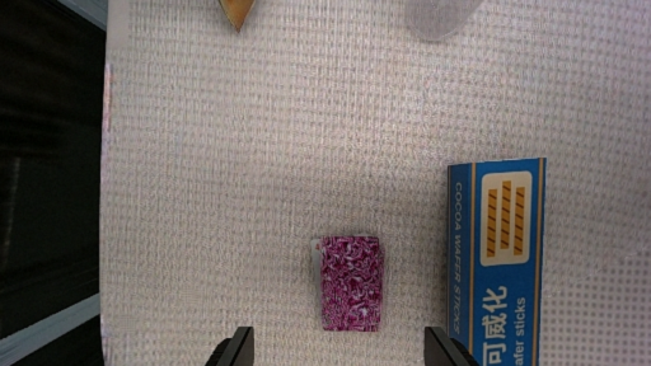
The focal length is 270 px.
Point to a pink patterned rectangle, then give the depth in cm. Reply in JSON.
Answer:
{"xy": [370, 329], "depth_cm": 26.4}

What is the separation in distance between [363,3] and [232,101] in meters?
0.160

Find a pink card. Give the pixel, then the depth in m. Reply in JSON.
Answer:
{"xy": [338, 284], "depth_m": 0.259}

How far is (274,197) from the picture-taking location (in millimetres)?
266

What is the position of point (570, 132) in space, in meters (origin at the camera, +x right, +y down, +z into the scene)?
(0.237, -0.049, 0.258)

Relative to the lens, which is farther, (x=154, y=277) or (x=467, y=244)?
(x=154, y=277)

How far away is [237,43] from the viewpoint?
26.4 cm

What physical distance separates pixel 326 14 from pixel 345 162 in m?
0.145

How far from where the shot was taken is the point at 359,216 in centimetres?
26.5

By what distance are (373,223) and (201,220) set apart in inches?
6.79

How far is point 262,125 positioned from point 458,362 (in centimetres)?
23.5

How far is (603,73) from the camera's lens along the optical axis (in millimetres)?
256

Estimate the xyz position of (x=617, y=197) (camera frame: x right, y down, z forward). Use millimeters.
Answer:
(283, 14, 259)

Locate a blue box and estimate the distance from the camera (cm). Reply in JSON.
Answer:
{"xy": [505, 263], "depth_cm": 22.3}

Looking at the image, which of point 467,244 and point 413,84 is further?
point 413,84

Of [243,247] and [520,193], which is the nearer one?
[520,193]

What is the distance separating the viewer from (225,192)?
267 mm

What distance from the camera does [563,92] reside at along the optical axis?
25.8cm

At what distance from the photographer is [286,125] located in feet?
0.868

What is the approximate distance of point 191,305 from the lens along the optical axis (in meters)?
0.271
